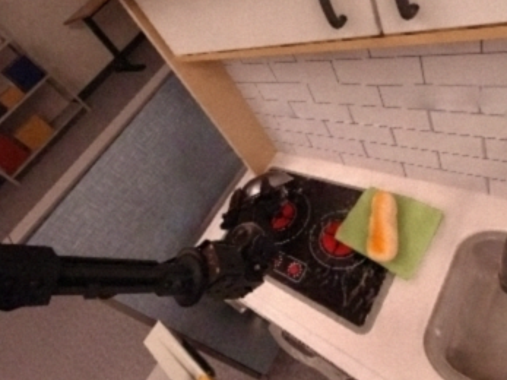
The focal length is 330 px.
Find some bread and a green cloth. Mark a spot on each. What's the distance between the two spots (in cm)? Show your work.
Bread: pixel (379, 243), depth ≈ 41.8 cm
Green cloth: pixel (409, 246), depth ≈ 42.4 cm
Gap in the image plane ≈ 4.3 cm
Depth gap = 42.4 − 41.8 = 0.6 cm
Distance = √(gap in the image plane² + depth gap²) = √(4.3² + 0.6²) = 4.3 cm
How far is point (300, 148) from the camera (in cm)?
61.2
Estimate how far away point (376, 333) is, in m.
0.390
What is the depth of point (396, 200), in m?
0.469
